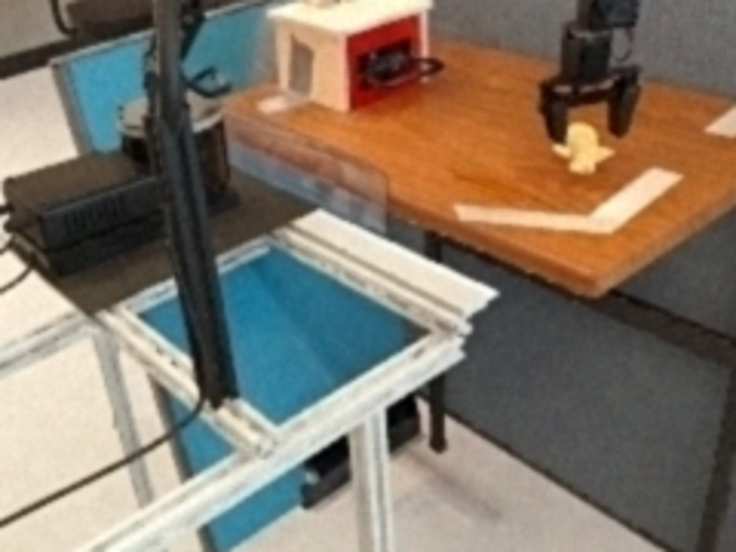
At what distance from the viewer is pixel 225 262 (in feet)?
2.558

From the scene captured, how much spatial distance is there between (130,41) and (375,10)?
0.349 metres

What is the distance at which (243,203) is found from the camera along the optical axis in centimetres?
78.8

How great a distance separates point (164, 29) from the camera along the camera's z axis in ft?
1.434

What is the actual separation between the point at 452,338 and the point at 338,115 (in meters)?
0.484

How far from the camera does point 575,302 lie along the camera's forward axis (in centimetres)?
126.1

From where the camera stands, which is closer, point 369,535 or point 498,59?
point 369,535

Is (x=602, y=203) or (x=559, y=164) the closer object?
(x=602, y=203)

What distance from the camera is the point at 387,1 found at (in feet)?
3.538

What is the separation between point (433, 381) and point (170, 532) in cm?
110.7

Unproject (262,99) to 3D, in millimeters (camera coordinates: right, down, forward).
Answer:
(-138, -229, 1107)

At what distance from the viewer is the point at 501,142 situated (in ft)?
3.079

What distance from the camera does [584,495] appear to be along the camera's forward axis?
1448 mm

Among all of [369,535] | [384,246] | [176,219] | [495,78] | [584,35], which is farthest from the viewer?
[495,78]

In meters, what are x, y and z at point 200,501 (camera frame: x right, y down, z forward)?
(-0.101, 0.135, 0.512)

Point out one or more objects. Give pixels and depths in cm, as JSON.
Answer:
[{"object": "beige box", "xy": [320, 23], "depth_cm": 101.6}, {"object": "black drawer handle", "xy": [378, 75], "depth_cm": 104.2}]

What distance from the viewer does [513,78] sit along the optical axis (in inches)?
43.51

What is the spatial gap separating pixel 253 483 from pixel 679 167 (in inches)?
21.31
